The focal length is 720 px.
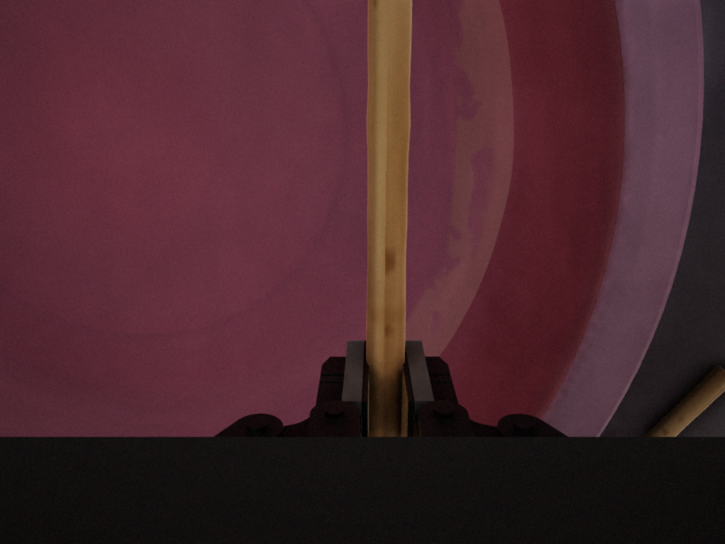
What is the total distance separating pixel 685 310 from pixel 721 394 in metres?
0.066

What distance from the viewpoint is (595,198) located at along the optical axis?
26.7 cm

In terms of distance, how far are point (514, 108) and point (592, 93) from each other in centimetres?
6.4

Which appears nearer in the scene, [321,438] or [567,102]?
[321,438]

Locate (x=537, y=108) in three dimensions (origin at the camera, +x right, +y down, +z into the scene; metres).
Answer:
(0.072, -0.068, 0.298)

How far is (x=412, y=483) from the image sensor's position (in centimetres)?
4.7

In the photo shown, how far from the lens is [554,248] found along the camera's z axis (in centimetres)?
29.5

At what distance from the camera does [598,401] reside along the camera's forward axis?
0.925ft

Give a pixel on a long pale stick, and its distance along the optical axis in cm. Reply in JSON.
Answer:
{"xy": [393, 176], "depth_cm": 17.7}

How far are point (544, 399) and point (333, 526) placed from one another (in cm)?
25.9

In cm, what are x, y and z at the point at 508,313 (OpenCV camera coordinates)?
(6.6, 1.9, 32.3)

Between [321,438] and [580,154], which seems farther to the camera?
[580,154]

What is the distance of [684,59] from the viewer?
0.770 ft

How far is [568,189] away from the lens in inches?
11.15

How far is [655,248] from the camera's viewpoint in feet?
0.847

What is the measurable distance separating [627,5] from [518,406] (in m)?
0.159

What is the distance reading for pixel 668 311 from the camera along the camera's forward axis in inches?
16.77
